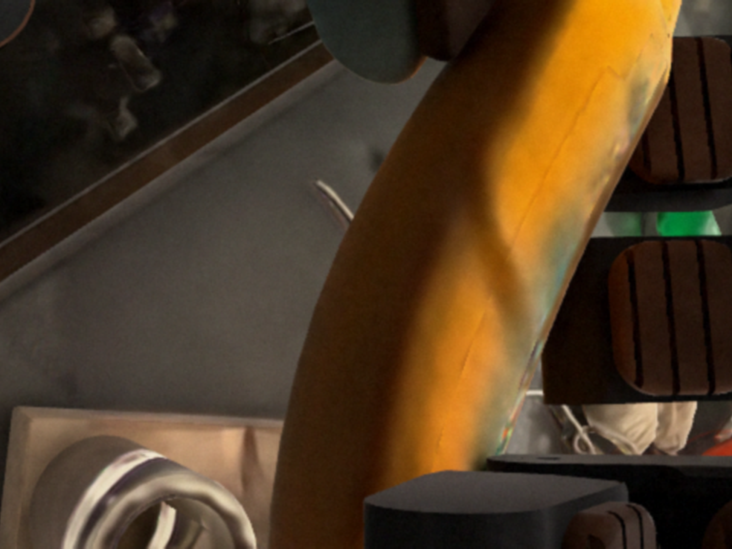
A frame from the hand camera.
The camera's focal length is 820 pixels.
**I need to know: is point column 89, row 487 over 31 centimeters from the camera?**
No

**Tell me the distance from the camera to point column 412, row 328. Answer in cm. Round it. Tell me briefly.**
About 7 centimeters.

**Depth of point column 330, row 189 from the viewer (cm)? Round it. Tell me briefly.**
25 centimeters.

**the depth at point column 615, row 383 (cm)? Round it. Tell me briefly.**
Maybe 10 centimeters.

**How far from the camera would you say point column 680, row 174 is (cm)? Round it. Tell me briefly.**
10 centimeters from the camera.

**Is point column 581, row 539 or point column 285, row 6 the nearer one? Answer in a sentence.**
Point column 581, row 539 is nearer.

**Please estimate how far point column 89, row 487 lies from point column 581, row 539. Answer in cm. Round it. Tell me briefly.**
14 centimeters or so.

